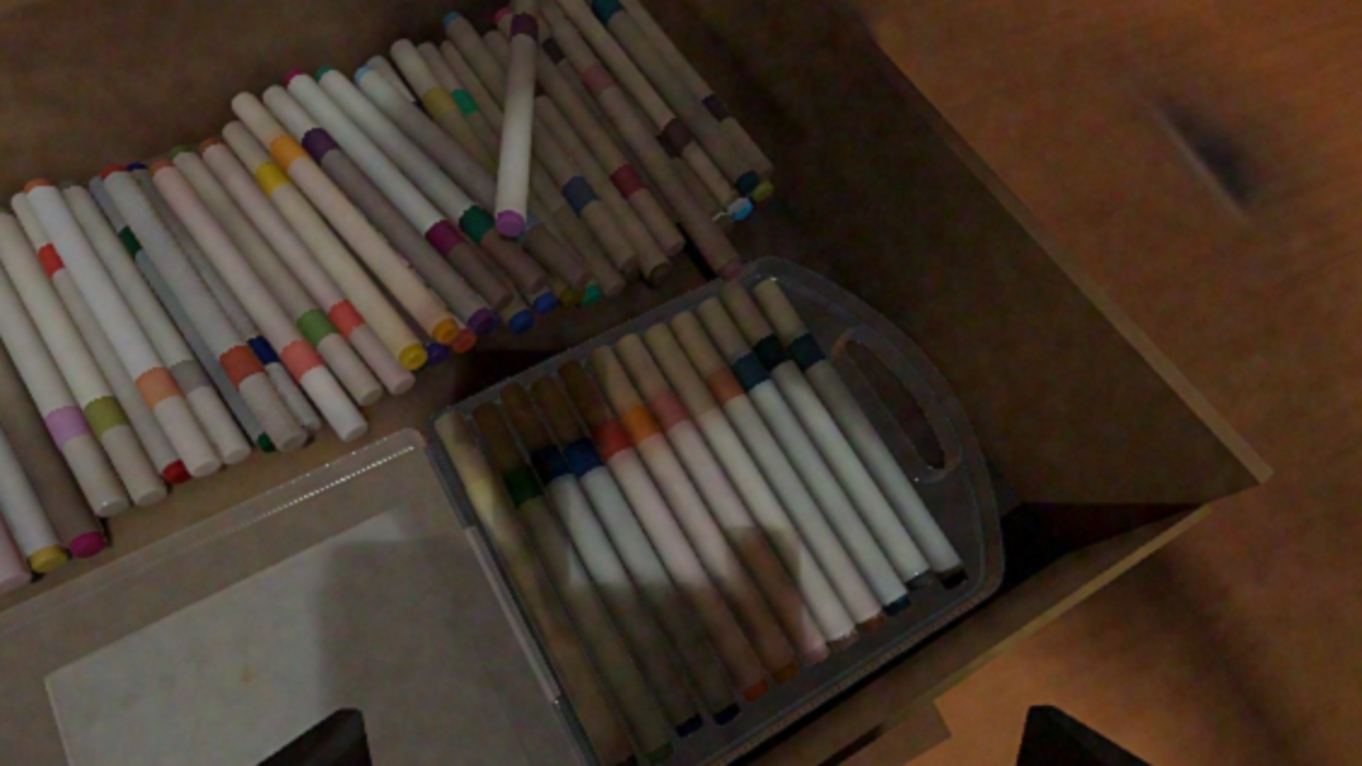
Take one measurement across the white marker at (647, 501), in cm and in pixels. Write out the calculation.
Actual size ≈ 12.6 cm
Edges: (567, 362), (760, 698)
Apparent size = √((760 - 567)² + (698 - 362)²) = 387 px
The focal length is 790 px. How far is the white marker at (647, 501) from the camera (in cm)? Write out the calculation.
Distance from the camera = focal length · actual size / apparent size = 790 · 12.6 / 387 = 25.7 cm
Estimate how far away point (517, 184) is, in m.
0.268
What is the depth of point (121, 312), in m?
0.262
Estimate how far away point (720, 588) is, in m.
0.254
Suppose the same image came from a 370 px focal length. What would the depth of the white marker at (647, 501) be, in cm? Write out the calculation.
Distance from the camera = focal length · actual size / apparent size = 370 · 12.6 / 387 = 12.0 cm
